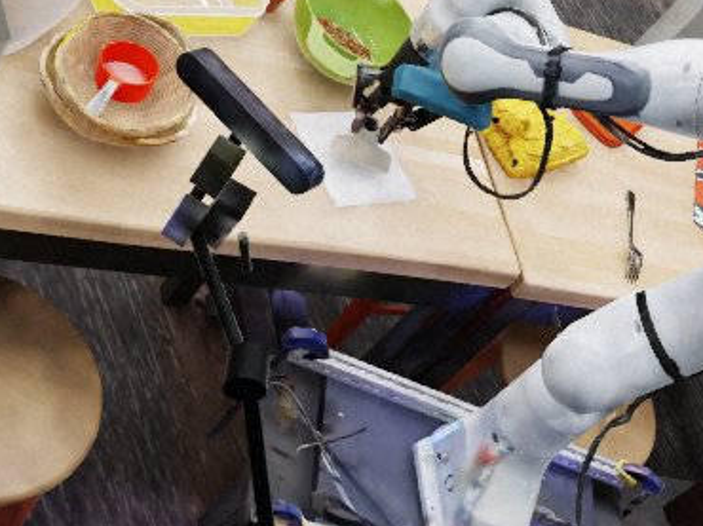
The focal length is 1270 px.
[INFO] camera-to-spot at (424, 69) distance: 5 feet
[INFO] farther from camera (the spot at (190, 126) vs the spot at (373, 25)): the spot at (373, 25)
[INFO] farther from viewpoint the spot at (694, 169) vs the spot at (312, 18): the spot at (694, 169)
[INFO] the green bowl @ (367, 12) camera depth: 6 feet
[INFO] the spot at (38, 361) z distance from camera: 6 feet
